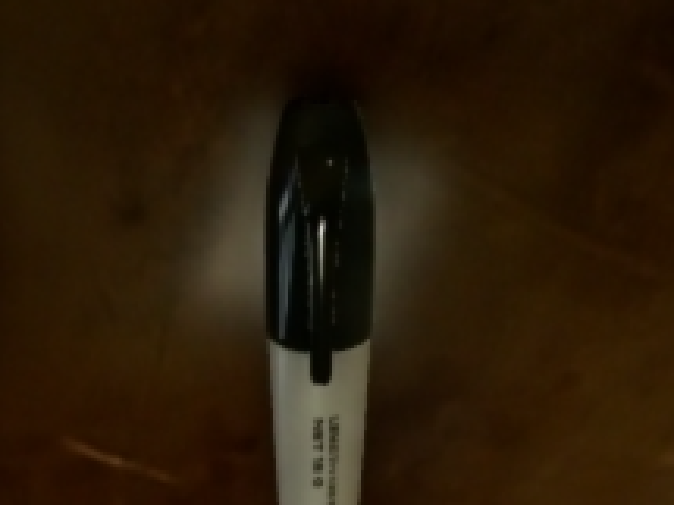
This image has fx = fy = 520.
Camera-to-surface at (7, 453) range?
6 inches
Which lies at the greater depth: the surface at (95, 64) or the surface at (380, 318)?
the surface at (380, 318)
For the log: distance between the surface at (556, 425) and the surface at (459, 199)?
3 inches
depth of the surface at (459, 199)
4 inches
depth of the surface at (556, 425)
6 inches
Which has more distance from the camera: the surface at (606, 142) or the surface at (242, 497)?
the surface at (242, 497)
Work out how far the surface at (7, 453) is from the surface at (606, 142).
6 inches
